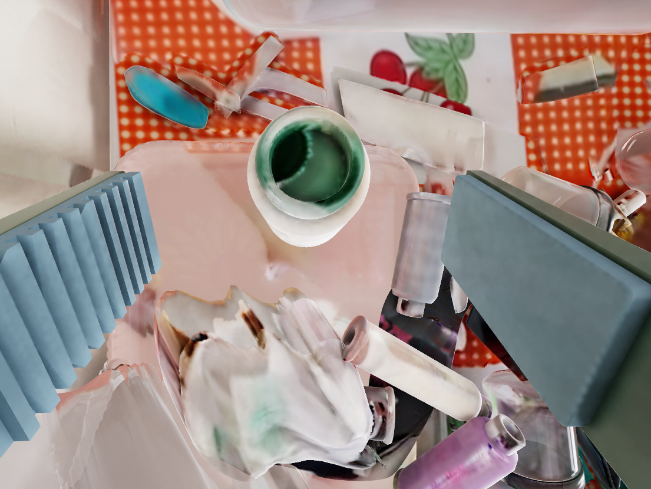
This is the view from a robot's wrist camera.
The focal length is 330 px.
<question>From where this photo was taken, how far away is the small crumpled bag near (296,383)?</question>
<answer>The distance from the camera to the small crumpled bag near (296,383) comes out to 0.156m.</answer>
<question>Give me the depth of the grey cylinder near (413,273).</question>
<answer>The picture puts the grey cylinder near (413,273) at a depth of 0.168m.</answer>
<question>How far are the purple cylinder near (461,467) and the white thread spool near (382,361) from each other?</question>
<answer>Straight-line distance, the purple cylinder near (461,467) to the white thread spool near (382,361): 0.058m.</answer>
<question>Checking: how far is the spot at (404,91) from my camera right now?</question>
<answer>The estimated depth of the spot at (404,91) from the camera is 0.189m.</answer>
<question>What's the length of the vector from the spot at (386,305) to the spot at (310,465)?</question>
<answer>Going straight from the spot at (386,305) to the spot at (310,465) covers 0.092m.</answer>
